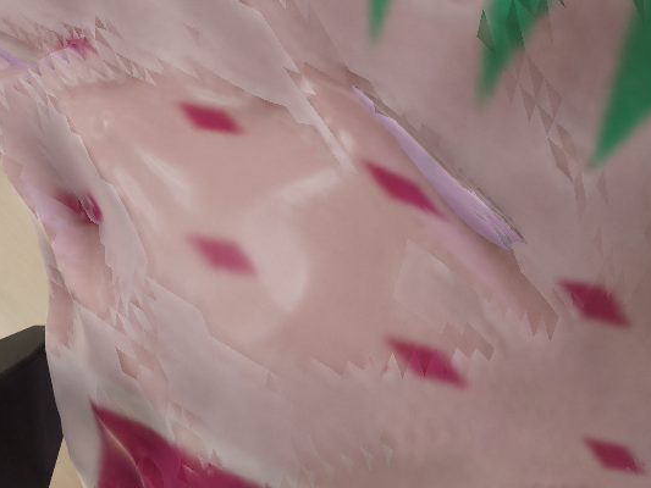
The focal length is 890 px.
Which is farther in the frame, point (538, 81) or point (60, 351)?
point (60, 351)

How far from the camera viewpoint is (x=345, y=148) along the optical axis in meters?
0.07

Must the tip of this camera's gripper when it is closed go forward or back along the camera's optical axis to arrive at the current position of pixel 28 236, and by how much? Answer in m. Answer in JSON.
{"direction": "forward", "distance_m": 0.187}

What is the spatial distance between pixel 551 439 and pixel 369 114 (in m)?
0.04

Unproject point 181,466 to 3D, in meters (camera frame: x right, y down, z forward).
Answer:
(-0.012, 0.019, 0.075)

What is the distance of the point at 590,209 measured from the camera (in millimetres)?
71

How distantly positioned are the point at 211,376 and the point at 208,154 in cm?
1.8

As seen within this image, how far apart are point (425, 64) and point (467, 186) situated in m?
0.01

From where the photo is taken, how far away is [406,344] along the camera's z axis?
70 millimetres

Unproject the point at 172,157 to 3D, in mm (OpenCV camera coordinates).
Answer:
(-12, -7, 72)

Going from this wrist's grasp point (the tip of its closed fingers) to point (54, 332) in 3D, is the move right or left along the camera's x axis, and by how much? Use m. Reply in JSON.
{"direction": "left", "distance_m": 0.033}

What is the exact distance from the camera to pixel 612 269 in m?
0.07

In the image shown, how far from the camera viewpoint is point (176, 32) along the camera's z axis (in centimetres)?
7.6

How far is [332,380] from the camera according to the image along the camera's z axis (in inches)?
2.68

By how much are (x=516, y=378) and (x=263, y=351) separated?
0.079 ft

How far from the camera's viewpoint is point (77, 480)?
0.818 feet

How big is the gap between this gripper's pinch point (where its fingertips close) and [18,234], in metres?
0.22

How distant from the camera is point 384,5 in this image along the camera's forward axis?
0.07 meters

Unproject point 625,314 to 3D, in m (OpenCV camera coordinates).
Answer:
(0.026, 0.006, 0.079)

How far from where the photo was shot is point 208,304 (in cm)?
6.9

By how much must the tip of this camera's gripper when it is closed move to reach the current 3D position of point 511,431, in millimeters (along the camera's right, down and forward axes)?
(11, 1, -30)

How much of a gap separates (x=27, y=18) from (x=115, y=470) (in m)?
0.05
